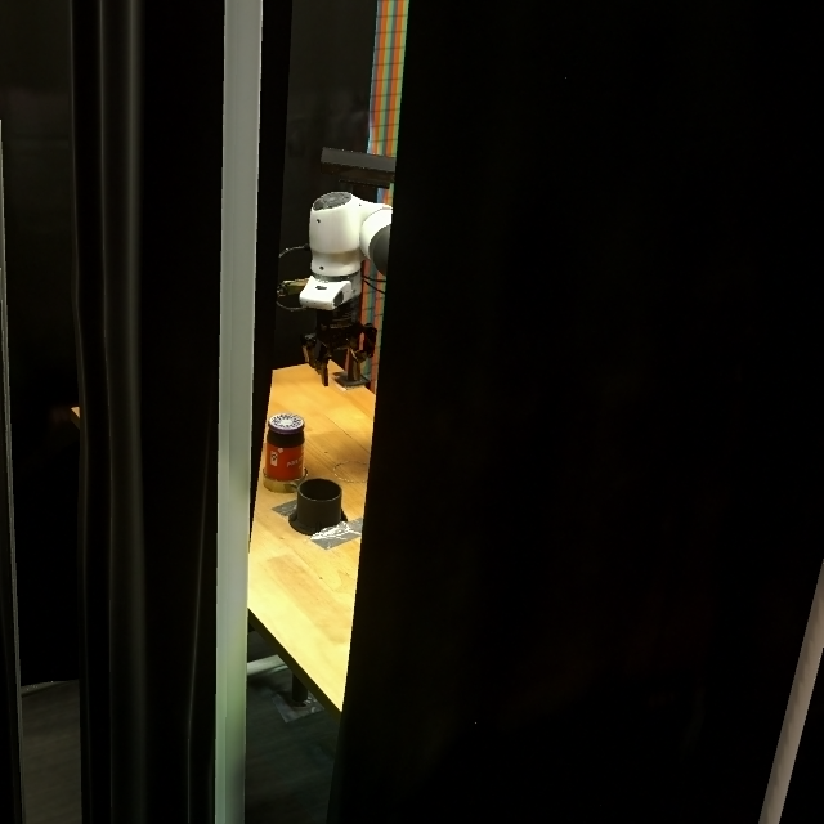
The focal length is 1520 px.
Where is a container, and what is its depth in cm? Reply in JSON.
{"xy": [283, 458], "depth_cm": 276.4}
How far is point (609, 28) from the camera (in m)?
1.734
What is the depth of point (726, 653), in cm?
241.6
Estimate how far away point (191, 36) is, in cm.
173.2
